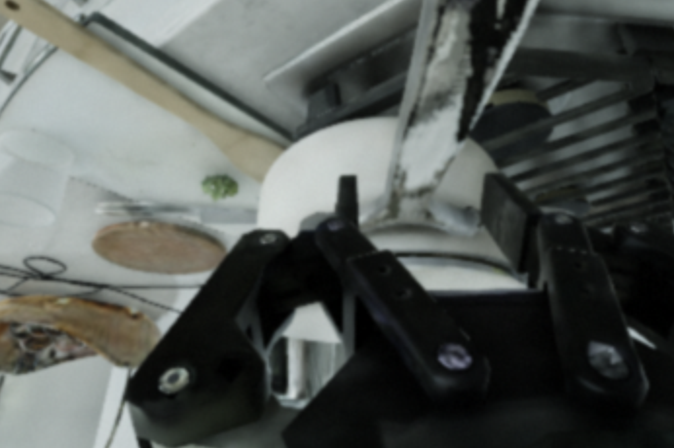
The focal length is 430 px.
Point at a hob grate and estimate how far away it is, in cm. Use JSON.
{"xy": [673, 125], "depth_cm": 34.2}
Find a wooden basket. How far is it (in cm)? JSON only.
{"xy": [84, 320], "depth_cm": 78.1}
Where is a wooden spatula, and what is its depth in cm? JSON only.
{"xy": [263, 154], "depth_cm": 40.8}
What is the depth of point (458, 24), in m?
0.094
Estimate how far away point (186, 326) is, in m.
0.088
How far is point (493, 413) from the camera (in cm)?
7.1
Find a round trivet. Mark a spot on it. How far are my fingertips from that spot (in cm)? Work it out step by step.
Where the fingertips would meet: at (419, 191), depth ≈ 17.4 cm
Round trivet: at (160, 254), depth ≈ 62.5 cm
Ahead = object depth - fingertip depth = 62.5 - 17.4 = 45.1 cm
Right of the fingertips ≈ -29.4 cm
Down from the fingertips ≈ 11.6 cm
Straight-line distance = √(ahead² + right² + down²) = √(45.1² + (-29.4)² + 11.6²) = 55.1 cm
